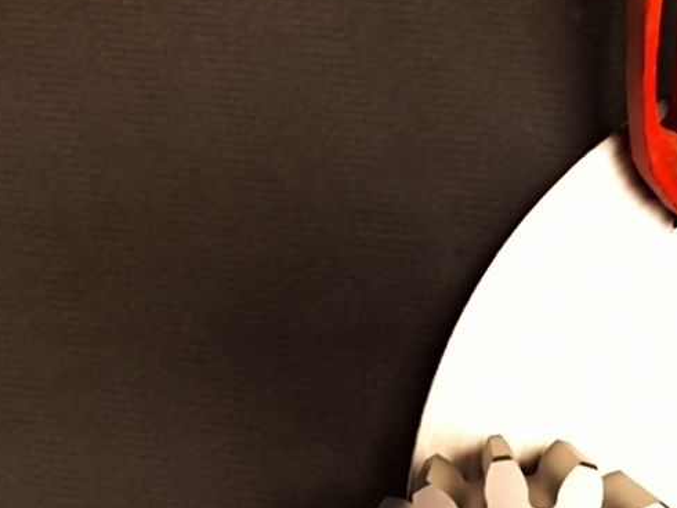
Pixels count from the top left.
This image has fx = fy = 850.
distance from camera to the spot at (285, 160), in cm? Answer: The camera sees the spot at (285, 160) at a depth of 12.5cm.
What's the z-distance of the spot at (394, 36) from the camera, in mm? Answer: The spot at (394, 36) is at a depth of 124mm.
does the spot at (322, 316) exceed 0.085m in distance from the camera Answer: Yes.
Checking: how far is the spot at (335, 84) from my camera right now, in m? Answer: The distance between the lens and the spot at (335, 84) is 0.125m.
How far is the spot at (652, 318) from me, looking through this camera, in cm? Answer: The camera is separated from the spot at (652, 318) by 10.6cm.
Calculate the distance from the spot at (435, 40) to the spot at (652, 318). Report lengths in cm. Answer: A straight line from the spot at (435, 40) to the spot at (652, 318) would be 4.9cm long.
